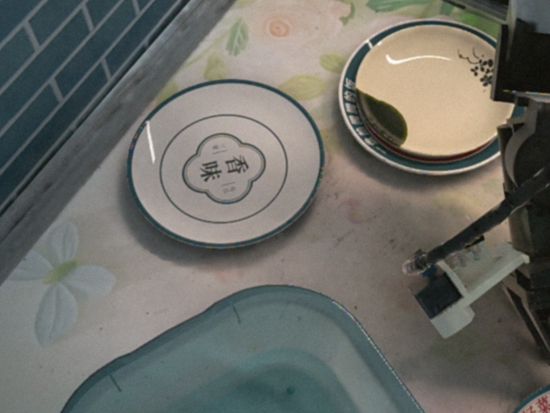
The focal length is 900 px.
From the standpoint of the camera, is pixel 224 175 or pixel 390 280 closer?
pixel 390 280

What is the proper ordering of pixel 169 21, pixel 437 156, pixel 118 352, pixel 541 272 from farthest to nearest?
pixel 169 21 → pixel 437 156 → pixel 118 352 → pixel 541 272

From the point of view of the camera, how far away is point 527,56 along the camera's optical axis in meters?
0.645

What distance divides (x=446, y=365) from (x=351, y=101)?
0.887 ft

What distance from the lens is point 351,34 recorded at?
3.003 ft

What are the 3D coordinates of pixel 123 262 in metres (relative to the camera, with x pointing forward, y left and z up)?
(0.809, 0.133, -0.050)

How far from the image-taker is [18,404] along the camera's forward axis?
2.471 ft

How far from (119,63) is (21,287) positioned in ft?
0.878

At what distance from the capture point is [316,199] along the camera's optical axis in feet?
2.705

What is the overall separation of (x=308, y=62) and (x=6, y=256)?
1.131ft

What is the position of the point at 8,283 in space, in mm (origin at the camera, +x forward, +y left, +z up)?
(808, 232, -68)

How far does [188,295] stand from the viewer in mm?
789

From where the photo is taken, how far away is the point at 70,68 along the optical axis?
2.869 feet

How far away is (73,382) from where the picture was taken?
2.489ft

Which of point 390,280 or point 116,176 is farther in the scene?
point 116,176

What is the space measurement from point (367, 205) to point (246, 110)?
0.502 ft

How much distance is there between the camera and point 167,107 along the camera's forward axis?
2.838 feet

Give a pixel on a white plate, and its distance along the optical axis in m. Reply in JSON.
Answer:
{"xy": [193, 152], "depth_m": 0.852}

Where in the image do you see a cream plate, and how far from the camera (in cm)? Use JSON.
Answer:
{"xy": [435, 103], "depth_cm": 85.4}
